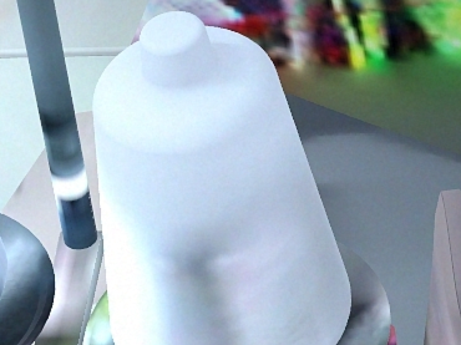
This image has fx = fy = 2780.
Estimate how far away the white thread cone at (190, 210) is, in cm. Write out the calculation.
Actual size ≈ 9.0 cm
Endpoints: (103, 240), (311, 171)
Size in pixels = √((311 - 103)² + (240 - 171)²) = 219 px
Distance = focal length · actual size / size in pixels = 2780 · 9.0 / 219 = 114.2 cm
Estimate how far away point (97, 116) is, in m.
1.12
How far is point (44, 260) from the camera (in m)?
1.27
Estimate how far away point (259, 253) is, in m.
1.13
